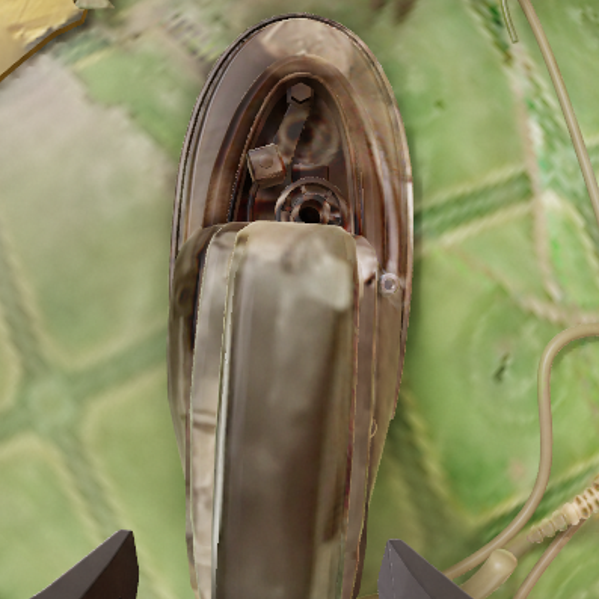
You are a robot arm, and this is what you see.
I'd like to know which is nearer the camera: the spot at (302, 549) or the spot at (397, 227). Format: JSON
Answer:
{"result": "spot at (302, 549)"}
How long would a straight line from the spot at (121, 587) to the rusty clothes iron at (270, 364) be, in cm? Format: JSON
Answer:
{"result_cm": 5.3}
Along the viewing direction, how far away is the spot at (210, 195), in cm? Format: JSON
Answer:
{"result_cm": 20.6}
what is distance of the rusty clothes iron at (270, 364) to the camera
Give it in cm. Format: JSON
Answer:
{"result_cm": 10.1}
Given the spot at (343, 144) and the spot at (227, 533), return the one farther from the camera. Format: JSON
Answer:
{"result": "spot at (343, 144)"}
Do you think the spot at (353, 135) or the spot at (121, 587) is closer to the camera? Format: JSON
Answer:
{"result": "spot at (121, 587)"}
